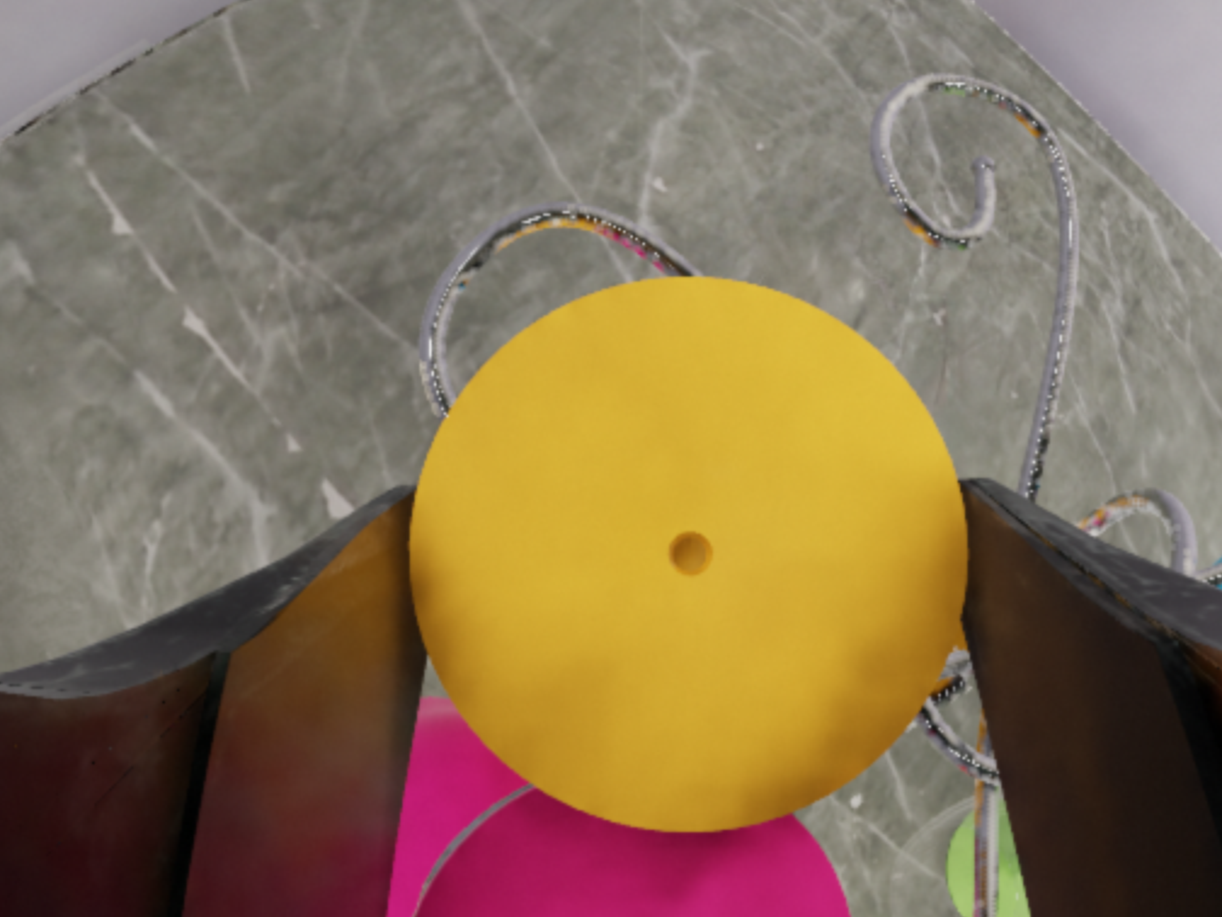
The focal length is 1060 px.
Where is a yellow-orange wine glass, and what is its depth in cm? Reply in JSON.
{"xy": [760, 525], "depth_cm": 14.2}
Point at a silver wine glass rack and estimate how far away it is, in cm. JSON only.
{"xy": [1070, 263], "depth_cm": 23.7}
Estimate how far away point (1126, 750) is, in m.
0.088
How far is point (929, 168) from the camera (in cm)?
69.7
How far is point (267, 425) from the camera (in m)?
0.489
